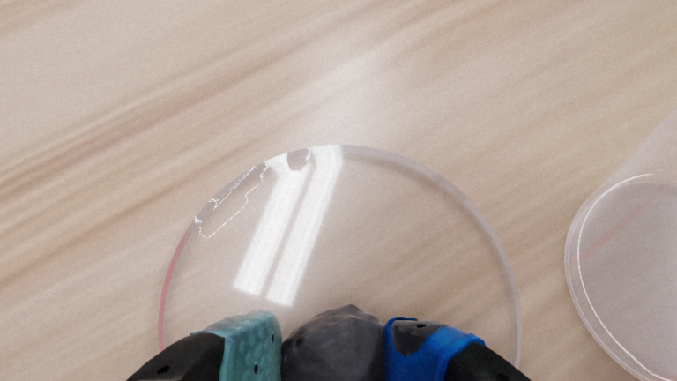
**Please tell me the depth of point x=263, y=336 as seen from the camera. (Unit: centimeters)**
about 9.9 centimeters

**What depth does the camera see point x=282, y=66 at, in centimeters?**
about 16.6 centimeters

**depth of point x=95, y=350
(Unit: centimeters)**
about 12.8 centimeters

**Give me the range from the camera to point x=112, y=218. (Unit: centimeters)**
about 14.3 centimeters

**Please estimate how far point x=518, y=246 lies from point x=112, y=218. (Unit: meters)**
about 0.116 meters

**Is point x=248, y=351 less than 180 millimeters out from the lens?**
yes

